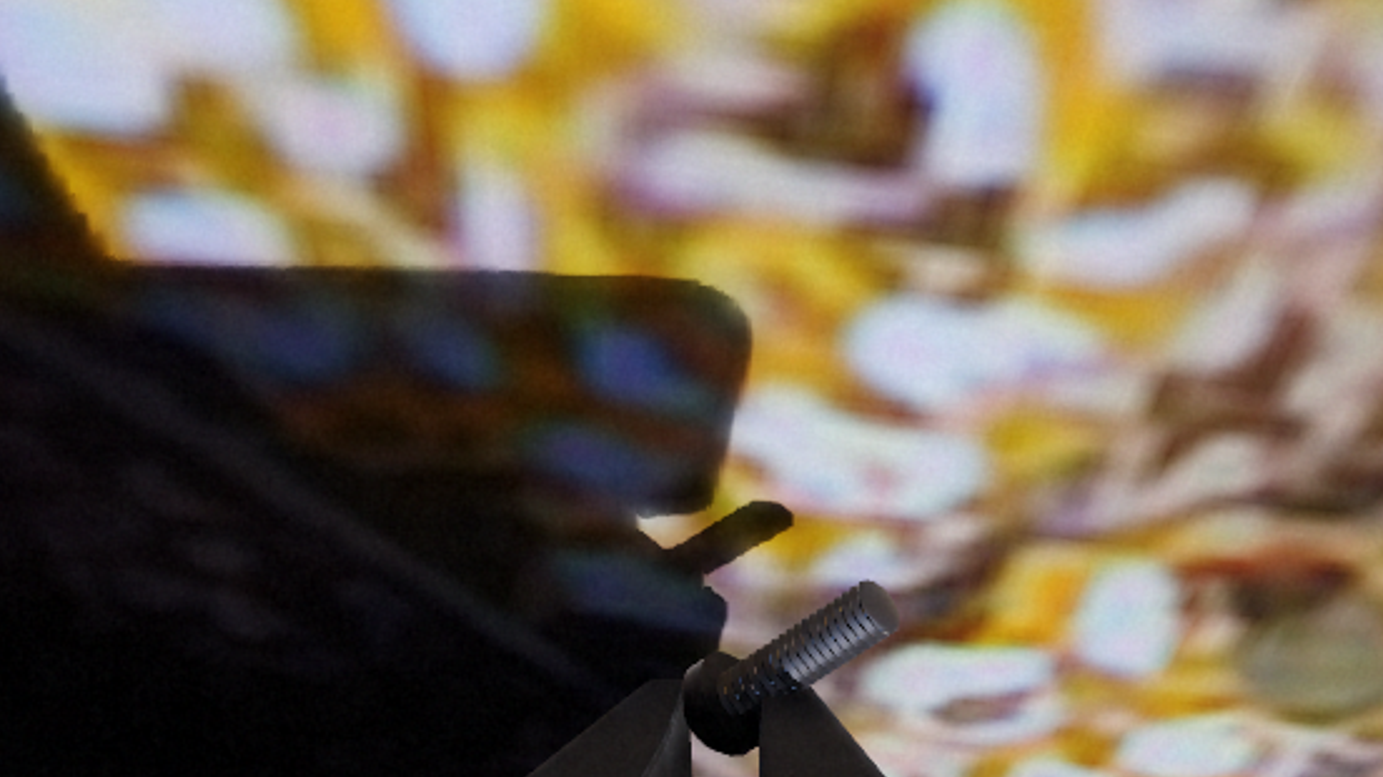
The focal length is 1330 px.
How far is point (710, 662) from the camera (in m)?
0.089
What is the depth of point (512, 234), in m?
0.078
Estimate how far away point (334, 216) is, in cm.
7.7
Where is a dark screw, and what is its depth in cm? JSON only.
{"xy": [712, 703], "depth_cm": 8.7}
